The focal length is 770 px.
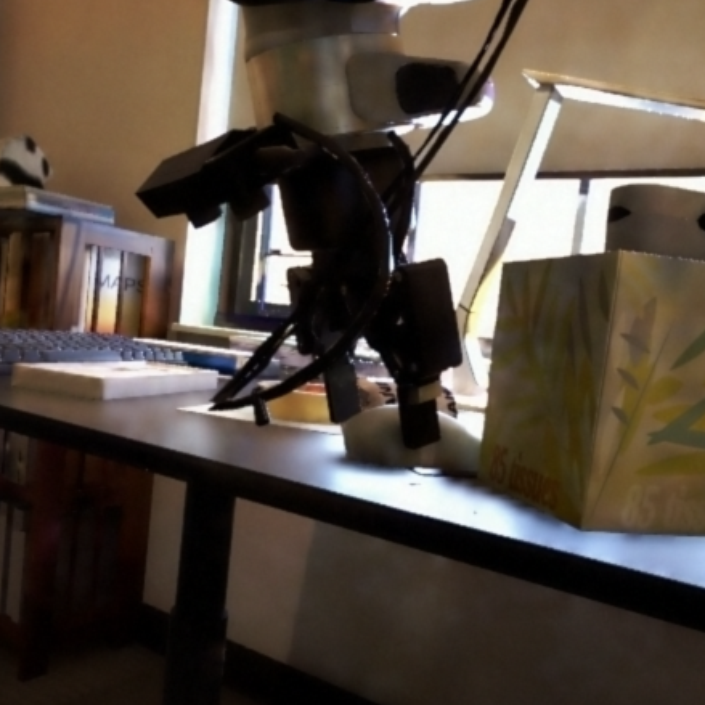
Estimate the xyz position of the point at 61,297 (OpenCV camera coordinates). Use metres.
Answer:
(-0.582, -0.108, 1.545)

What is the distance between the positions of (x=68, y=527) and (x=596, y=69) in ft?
4.574

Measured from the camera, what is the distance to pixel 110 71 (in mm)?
1921

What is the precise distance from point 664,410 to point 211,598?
0.719 metres

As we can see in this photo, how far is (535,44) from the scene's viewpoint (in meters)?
1.369

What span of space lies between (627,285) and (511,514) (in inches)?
4.78

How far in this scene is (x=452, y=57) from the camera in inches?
57.42

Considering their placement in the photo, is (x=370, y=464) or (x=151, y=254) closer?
(x=370, y=464)

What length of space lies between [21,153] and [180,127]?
14.35 inches

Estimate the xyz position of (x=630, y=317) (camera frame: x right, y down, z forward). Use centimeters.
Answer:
(12.5, -1.6, 35.3)

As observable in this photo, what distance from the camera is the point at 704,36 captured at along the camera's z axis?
1219mm

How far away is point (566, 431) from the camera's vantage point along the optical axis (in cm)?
37.4

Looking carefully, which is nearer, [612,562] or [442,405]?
[612,562]

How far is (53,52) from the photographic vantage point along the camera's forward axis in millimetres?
2052

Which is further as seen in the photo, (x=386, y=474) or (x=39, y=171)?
(x=39, y=171)

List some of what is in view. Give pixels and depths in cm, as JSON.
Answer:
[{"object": "white flat box", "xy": [137, 384], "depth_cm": 66.8}, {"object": "white desk lamp", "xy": [469, 383], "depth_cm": 95.9}, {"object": "book", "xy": [32, 211], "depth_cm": 149.8}]

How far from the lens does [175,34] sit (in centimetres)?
179.3

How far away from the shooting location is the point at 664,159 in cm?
124.4
